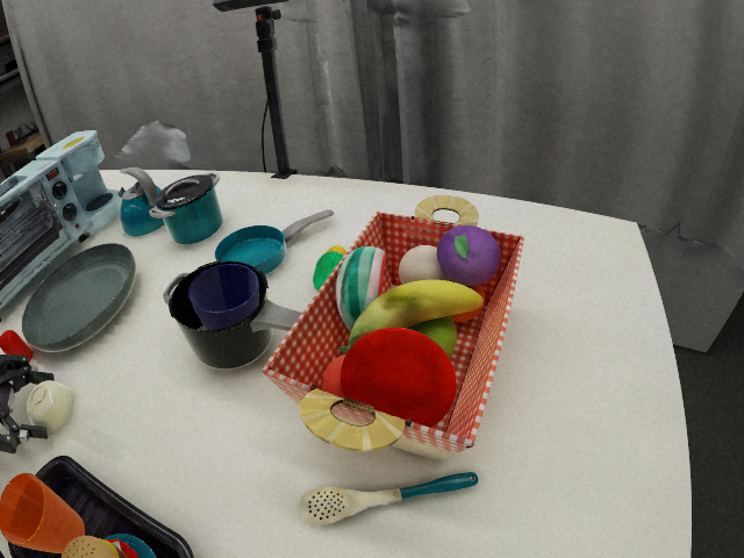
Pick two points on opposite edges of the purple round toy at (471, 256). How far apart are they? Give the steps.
Real span ≈ 7.1 cm
Endpoints: (439, 240), (497, 269)
Span in the image = √((497 - 439)² + (269 - 240)²) = 65 px
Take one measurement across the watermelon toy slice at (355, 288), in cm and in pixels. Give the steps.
Real span ≈ 4.7 cm
Endpoints: (336, 285), (381, 292)
Span in the image = √((381 - 336)² + (292 - 285)²) = 46 px
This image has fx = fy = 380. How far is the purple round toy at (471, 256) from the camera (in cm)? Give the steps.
Depth = focal length · real span / span in the image = 380 · 7.1 / 65 = 41.5 cm
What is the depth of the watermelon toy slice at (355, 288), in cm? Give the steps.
Depth = focal length · real span / span in the image = 380 · 4.7 / 46 = 38.8 cm
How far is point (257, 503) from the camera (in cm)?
30.9
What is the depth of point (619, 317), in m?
0.439
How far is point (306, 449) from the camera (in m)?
0.352
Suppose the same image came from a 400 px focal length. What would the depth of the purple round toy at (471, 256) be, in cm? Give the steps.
Depth = focal length · real span / span in the image = 400 · 7.1 / 65 = 43.7 cm
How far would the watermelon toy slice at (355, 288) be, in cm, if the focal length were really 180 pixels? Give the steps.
Depth = focal length · real span / span in the image = 180 · 4.7 / 46 = 18.4 cm
